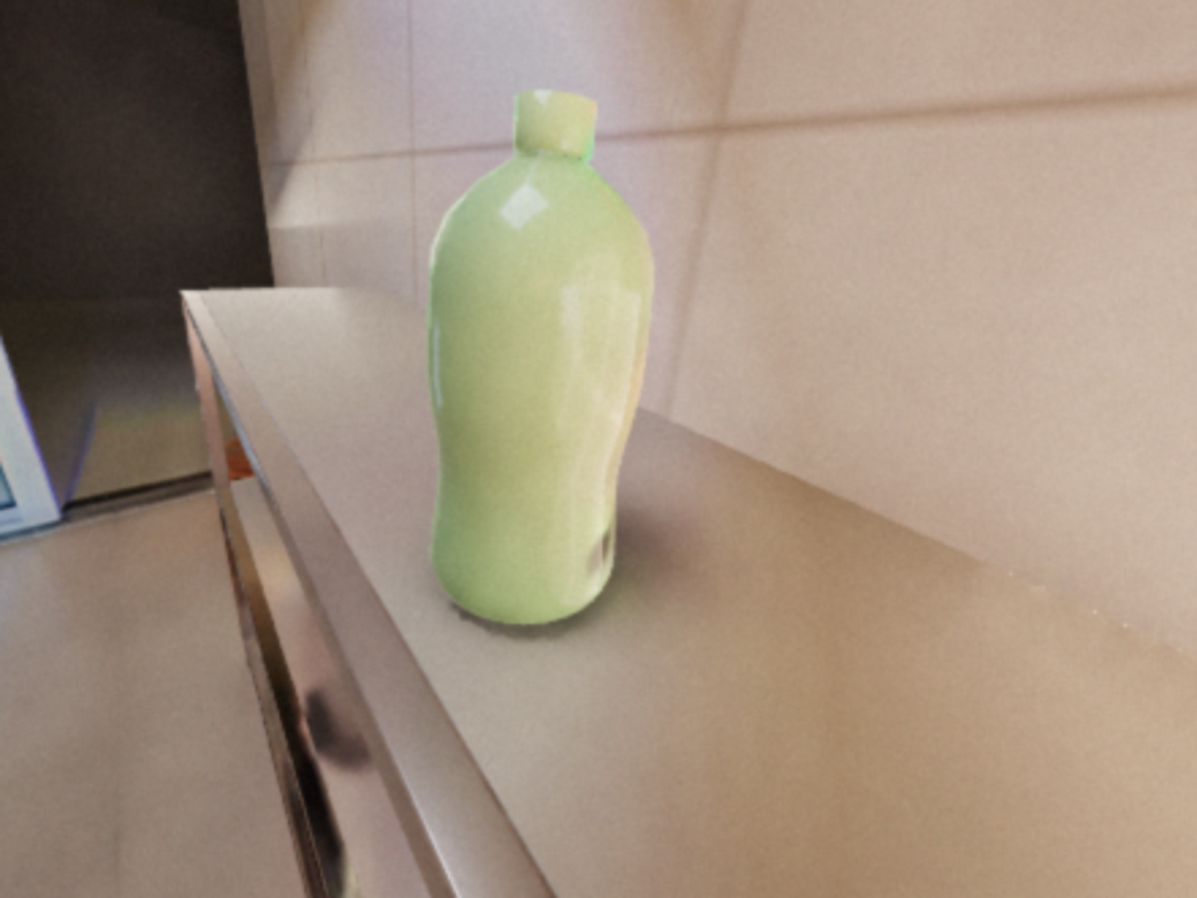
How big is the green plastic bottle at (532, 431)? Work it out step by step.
Real size ≈ 21.7 cm
Endpoints: (521, 623), (552, 90)
Size in the image = √((552 − 521)² + (623 − 90)²) = 534 px
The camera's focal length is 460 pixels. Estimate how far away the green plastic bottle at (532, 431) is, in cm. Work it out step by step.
Distance = focal length × real size ÷ size in the image = 460 × 21.7 ÷ 534 = 18.7 cm
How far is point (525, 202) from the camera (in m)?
0.16
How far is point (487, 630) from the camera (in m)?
0.22
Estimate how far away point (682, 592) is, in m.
0.25
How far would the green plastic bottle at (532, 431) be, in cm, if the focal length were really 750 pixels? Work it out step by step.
Distance = focal length × real size ÷ size in the image = 750 × 21.7 ÷ 534 = 30.5 cm
